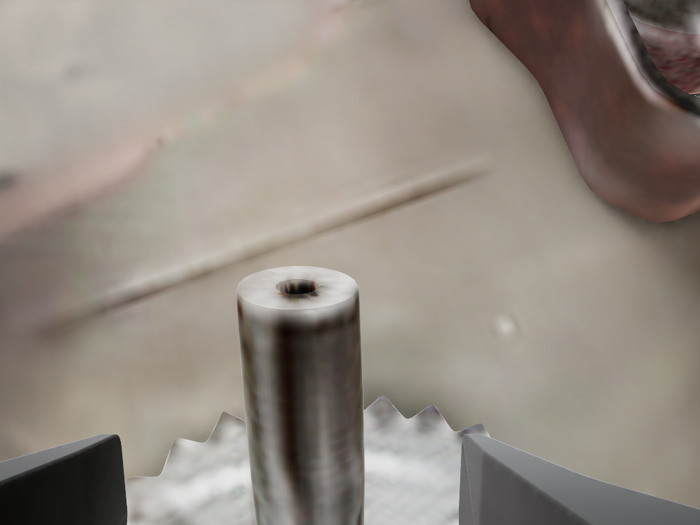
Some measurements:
Of the point at column 550, row 503 and the point at column 381, row 402, nearest the camera position is the point at column 550, row 503.
From the lens, the point at column 284, row 270 is about 4.4 inches away.
The depth of the point at column 383, row 413 is 7.1 inches.
In the real scene, the point at column 381, row 402 and the point at column 610, row 187 are separated by 3.1 inches, point to point.
